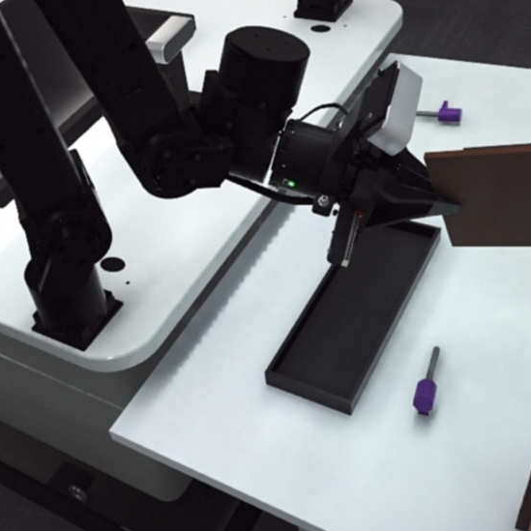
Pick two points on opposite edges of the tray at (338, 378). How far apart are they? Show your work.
True size ≈ 8.7 cm
Edge pixels: (317, 287), (395, 327)
Size in the image = √((395 - 317)² + (327 - 287)²) = 88 px
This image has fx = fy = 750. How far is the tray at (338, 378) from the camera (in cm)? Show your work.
Distance from the camera = focal length · true size / size in the image = 750 · 8.7 / 88 = 74.1 cm
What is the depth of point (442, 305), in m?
0.73
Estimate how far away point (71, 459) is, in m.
1.35
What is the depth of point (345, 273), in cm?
77.4
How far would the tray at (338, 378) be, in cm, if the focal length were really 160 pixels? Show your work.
Distance from the camera = focal length · true size / size in the image = 160 · 8.7 / 88 = 15.8 cm
